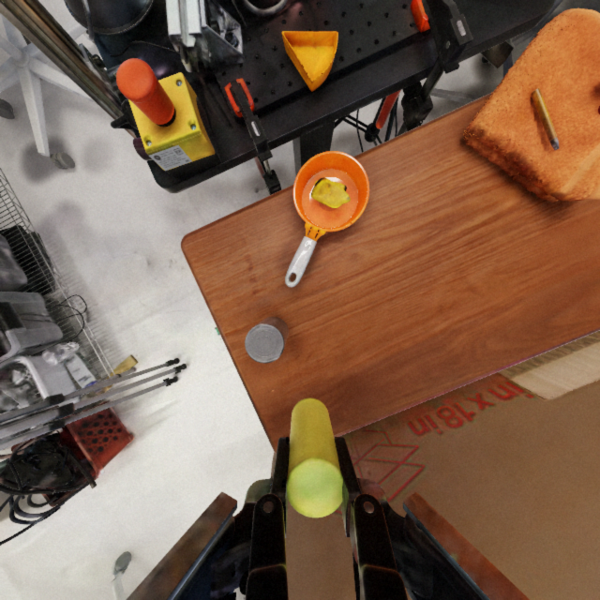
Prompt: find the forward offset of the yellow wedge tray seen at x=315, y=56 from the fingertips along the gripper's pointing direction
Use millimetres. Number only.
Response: 151

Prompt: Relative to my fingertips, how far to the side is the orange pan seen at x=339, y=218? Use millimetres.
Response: 45 to the right

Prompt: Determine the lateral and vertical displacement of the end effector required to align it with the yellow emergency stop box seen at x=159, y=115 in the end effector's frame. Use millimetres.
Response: 161 to the left, 294 up

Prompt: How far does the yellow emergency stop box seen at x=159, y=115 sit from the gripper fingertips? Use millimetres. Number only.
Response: 350

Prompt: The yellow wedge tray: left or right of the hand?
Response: right

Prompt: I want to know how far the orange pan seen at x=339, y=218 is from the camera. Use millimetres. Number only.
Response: 263

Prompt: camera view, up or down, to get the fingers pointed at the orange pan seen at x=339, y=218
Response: up

